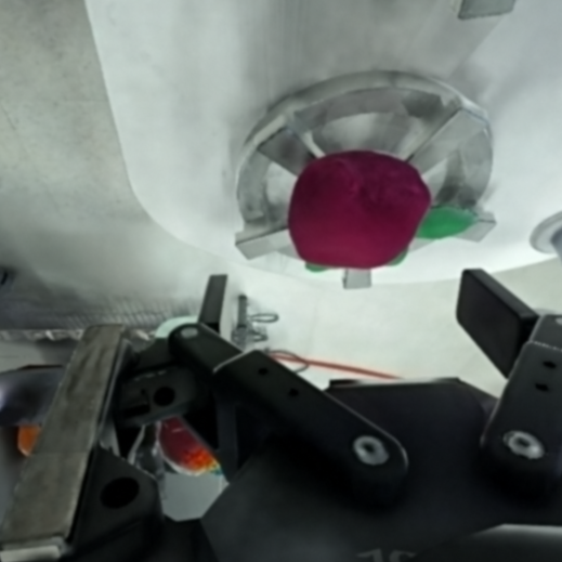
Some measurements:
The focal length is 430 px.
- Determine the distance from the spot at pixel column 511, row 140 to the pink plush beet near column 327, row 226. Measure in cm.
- Approx. 12.5 cm
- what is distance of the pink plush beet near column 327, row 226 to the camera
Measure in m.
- Approx. 0.155 m
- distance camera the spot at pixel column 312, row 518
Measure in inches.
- Approx. 2.8 in
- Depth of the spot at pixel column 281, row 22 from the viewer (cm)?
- Approx. 16.1 cm
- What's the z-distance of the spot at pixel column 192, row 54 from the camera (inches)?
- Approx. 6.7 in
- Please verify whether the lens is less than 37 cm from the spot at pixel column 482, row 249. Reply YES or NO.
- YES
